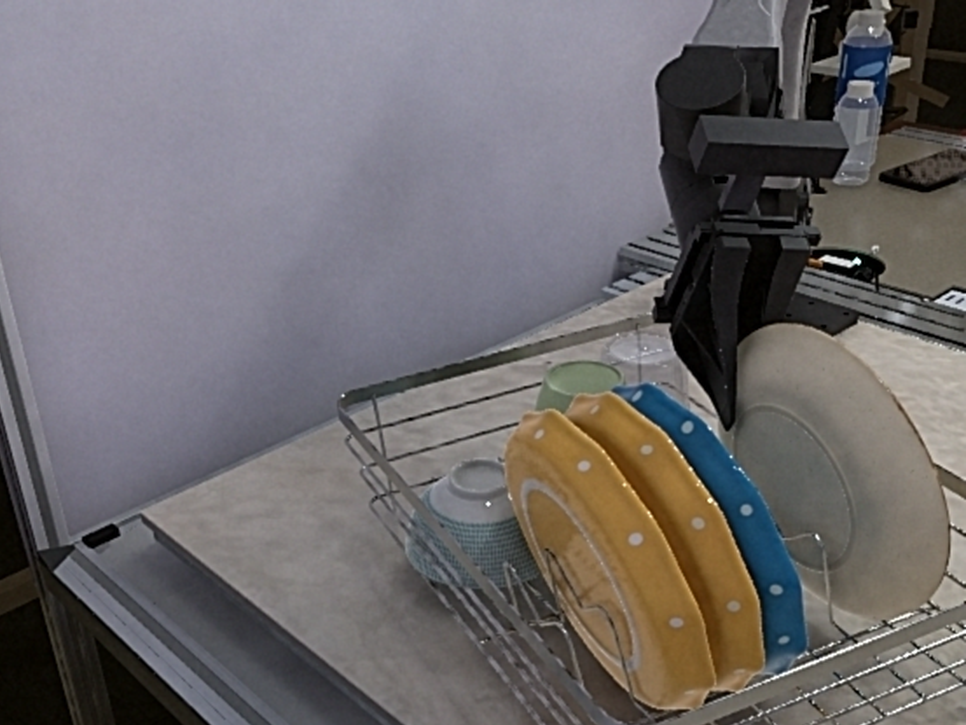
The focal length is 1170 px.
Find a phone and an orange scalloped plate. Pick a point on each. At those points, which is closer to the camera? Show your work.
Phone: pixel (926, 180), depth ≈ 149.9 cm
Orange scalloped plate: pixel (657, 633), depth ≈ 61.0 cm
Depths: 61.0 < 149.9
Closer to the camera: orange scalloped plate
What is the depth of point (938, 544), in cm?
65.8
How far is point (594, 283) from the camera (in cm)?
140.6
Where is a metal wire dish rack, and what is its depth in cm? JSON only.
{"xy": [890, 642], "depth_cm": 61.0}
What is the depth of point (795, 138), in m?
0.72
